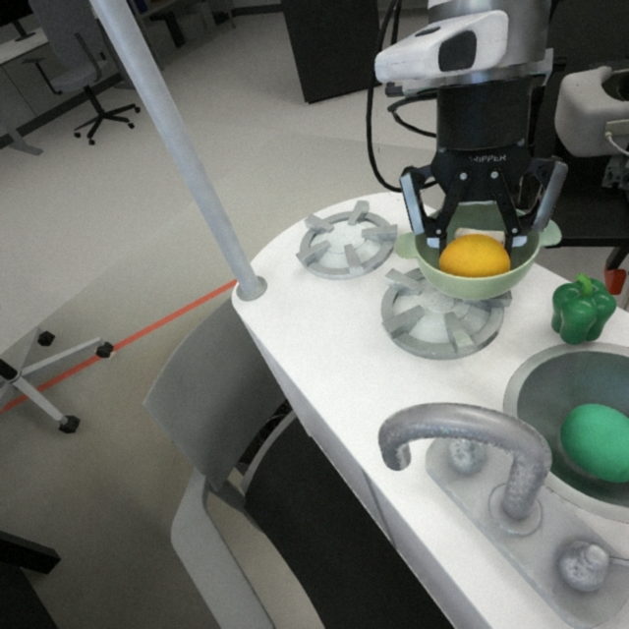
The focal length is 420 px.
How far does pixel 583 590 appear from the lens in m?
0.275

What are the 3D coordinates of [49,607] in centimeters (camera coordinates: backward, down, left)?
(-121.7, 84.4, 76.2)

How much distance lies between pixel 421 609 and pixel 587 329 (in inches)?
20.72

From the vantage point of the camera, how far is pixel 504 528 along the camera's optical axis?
1.015 feet

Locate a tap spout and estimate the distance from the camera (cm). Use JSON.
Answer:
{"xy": [396, 431], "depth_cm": 24.6}

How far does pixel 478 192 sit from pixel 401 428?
0.246m

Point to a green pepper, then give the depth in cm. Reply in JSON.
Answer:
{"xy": [577, 300], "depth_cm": 37.6}

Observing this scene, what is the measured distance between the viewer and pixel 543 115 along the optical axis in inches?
37.23

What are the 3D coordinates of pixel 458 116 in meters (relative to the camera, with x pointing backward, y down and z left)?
(-0.340, -0.159, -0.116)

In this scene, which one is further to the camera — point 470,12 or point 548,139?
point 548,139

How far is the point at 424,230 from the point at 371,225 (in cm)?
18.4

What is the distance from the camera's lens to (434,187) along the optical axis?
2130 mm

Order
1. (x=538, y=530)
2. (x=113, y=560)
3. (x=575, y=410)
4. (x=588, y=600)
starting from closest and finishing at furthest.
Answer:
(x=588, y=600), (x=538, y=530), (x=575, y=410), (x=113, y=560)

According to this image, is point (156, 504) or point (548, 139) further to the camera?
point (156, 504)

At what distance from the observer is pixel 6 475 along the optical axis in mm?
1563

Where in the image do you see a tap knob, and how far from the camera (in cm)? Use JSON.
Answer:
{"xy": [581, 563], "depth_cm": 26.0}

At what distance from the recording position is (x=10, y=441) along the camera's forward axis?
1665 mm

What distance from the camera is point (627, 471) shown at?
350 millimetres

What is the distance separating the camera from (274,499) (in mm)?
820

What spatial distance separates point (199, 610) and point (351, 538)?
661 mm
